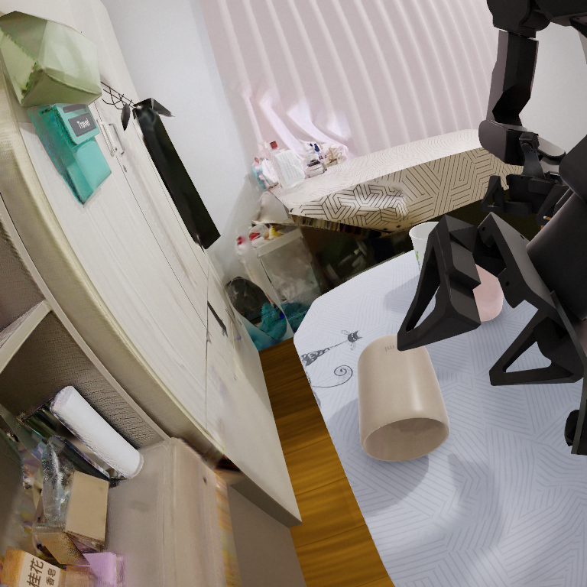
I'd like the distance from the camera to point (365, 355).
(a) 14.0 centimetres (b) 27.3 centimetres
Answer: b
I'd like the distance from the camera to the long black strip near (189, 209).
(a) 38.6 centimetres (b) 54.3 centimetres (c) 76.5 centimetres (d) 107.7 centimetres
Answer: c
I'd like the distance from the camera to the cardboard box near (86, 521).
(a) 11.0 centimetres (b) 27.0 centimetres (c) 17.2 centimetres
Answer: b
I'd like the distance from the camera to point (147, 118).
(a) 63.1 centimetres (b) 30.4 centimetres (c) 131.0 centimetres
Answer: a
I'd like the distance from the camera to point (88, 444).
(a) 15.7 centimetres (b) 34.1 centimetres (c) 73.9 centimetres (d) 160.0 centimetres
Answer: b
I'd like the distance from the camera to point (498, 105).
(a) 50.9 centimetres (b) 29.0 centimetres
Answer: a
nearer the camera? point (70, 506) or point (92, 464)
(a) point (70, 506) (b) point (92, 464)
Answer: a
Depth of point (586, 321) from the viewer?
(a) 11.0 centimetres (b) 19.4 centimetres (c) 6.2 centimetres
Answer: a
